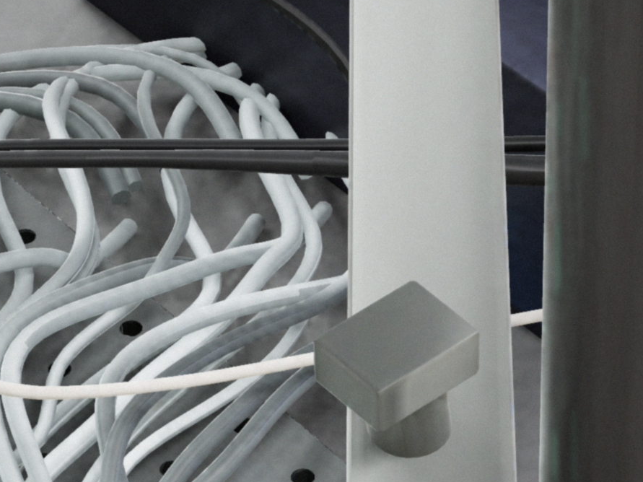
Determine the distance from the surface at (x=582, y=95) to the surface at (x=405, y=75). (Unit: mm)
63 mm
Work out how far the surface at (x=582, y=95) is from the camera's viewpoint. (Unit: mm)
498 mm
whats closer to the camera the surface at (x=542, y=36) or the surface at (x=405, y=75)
the surface at (x=405, y=75)
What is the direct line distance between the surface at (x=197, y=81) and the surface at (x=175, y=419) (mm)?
145 mm
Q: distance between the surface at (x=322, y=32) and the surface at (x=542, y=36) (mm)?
83 mm
